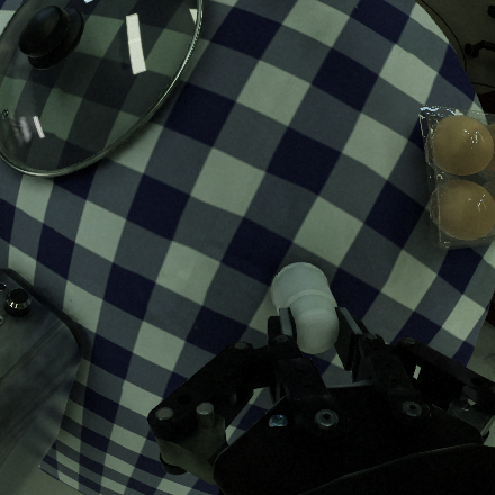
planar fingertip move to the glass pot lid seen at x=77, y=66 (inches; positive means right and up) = (-6.7, 7.4)
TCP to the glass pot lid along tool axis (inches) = 1.3
